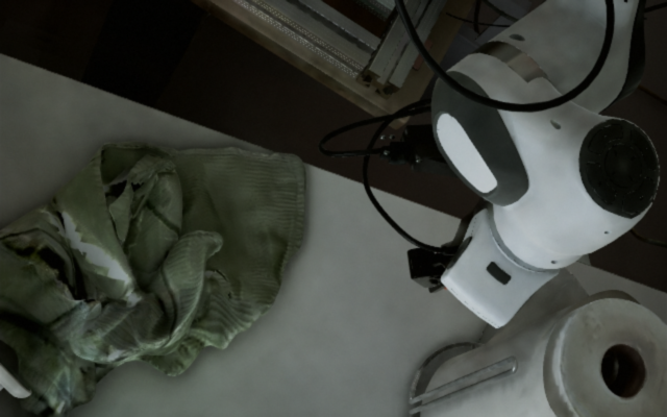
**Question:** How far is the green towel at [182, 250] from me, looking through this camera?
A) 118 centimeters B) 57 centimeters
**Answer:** A

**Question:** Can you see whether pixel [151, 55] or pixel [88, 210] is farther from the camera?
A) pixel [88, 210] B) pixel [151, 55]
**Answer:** B

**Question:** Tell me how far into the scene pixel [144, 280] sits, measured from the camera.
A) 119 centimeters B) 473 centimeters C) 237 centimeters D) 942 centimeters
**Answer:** A

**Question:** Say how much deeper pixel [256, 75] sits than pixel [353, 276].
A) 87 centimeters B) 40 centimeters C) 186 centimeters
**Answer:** A

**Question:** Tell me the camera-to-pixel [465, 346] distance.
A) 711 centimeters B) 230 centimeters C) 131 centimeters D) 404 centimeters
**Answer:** C

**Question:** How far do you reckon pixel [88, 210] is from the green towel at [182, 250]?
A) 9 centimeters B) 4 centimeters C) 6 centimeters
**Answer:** A

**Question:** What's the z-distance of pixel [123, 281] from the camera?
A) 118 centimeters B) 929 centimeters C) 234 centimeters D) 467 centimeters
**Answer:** A

